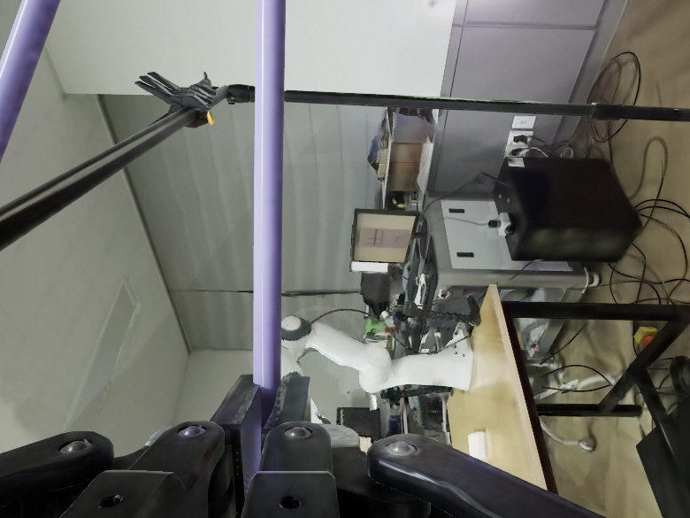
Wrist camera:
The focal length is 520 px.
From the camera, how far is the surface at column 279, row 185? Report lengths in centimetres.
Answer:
12.4 cm
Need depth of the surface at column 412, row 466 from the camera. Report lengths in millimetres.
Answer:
81 mm
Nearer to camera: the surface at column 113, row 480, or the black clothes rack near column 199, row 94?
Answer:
The surface at column 113, row 480
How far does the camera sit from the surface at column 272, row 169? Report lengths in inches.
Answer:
4.8 in
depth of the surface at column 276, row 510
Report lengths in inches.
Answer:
2.4 in
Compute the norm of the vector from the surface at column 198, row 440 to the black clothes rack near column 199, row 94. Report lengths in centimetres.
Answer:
73.6 cm
